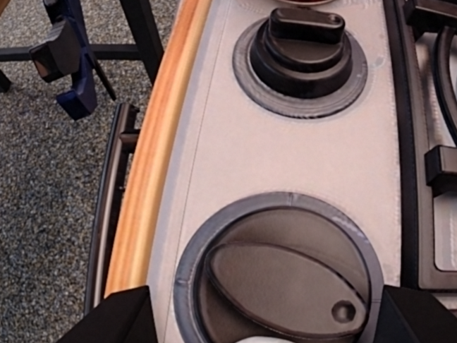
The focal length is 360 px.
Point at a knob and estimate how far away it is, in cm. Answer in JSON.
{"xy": [319, 47], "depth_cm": 10.8}
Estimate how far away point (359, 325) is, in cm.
7.1
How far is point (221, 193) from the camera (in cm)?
10.5
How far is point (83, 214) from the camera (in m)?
0.651
